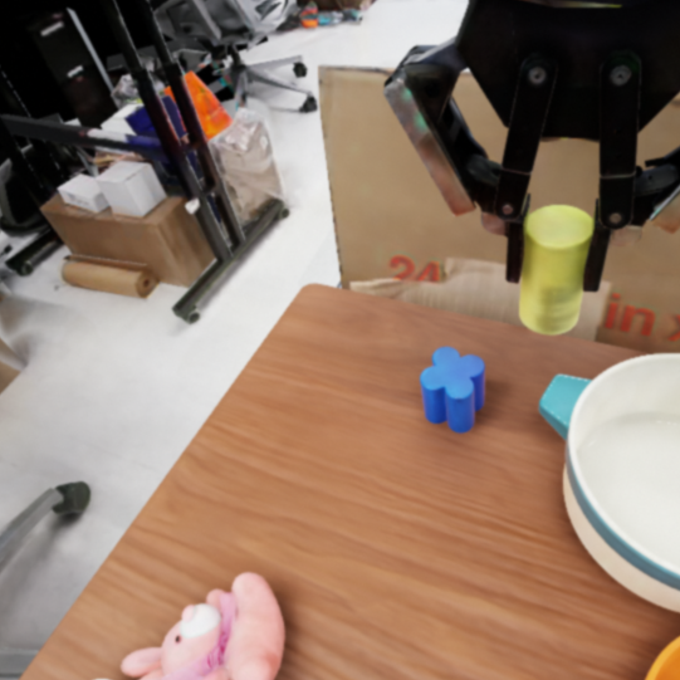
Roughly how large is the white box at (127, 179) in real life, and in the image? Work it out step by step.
Physical span ≈ 15.8 cm
Edges: (117, 162), (147, 212)
Apparent span = √((147 - 117)² + (212 - 162)²) = 58 px
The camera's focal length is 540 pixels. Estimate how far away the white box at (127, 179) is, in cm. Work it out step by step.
Depth = focal length × physical span / apparent span = 540 × 15.8 / 58 = 147.1 cm
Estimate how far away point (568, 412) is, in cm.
28.7
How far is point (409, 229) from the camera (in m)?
0.434
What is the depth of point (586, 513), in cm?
26.0
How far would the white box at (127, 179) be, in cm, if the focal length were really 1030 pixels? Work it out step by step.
Depth = focal length × physical span / apparent span = 1030 × 15.8 / 58 = 280.6 cm
